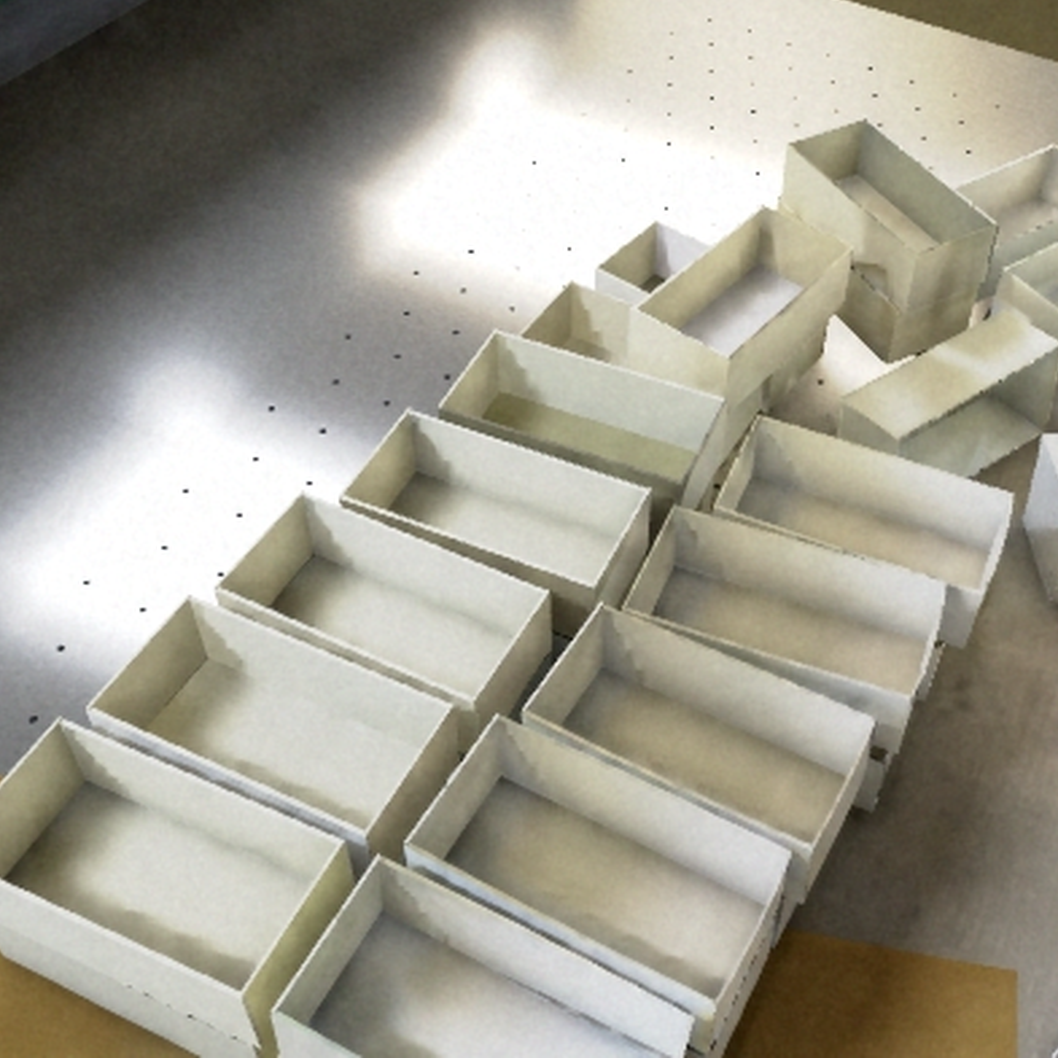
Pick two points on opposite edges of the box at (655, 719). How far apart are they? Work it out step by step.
True size ≈ 16.2 cm
Opposite edges: (552, 668), (846, 815)
Apparent size = √((846 − 552)² + (815 − 668)²) = 329 px
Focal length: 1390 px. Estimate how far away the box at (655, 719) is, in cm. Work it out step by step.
Depth = focal length × true size ÷ apparent size = 1390 × 16.2 ÷ 329 = 68.4 cm
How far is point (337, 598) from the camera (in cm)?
77.8
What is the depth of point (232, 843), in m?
0.67
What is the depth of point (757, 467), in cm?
85.4
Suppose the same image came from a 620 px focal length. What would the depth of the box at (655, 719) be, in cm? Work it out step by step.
Depth = focal length × true size ÷ apparent size = 620 × 16.2 ÷ 329 = 30.5 cm
